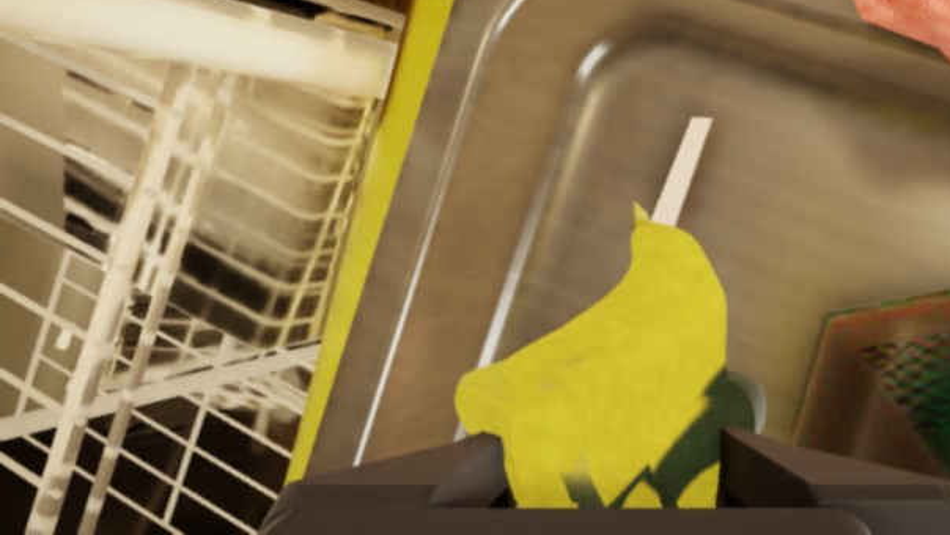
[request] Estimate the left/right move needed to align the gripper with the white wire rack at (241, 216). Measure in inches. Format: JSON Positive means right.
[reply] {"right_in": -8.1}
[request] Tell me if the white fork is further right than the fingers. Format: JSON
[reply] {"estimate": true}
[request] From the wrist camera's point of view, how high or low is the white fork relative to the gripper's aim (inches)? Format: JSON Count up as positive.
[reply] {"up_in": 0.4}
